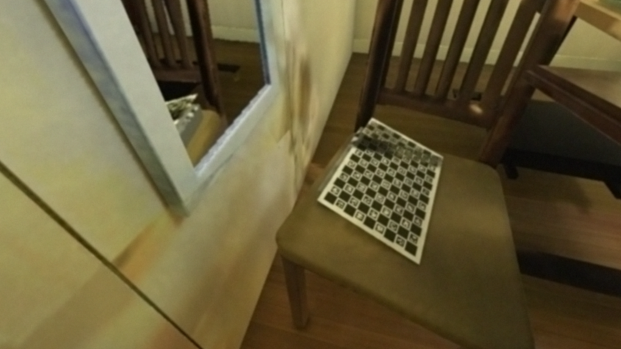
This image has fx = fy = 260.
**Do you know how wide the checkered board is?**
The width across the checkered board works out to 19.3 cm.

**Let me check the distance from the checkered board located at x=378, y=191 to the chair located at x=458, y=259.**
The vector from the checkered board located at x=378, y=191 to the chair located at x=458, y=259 has a length of 16.8 cm.

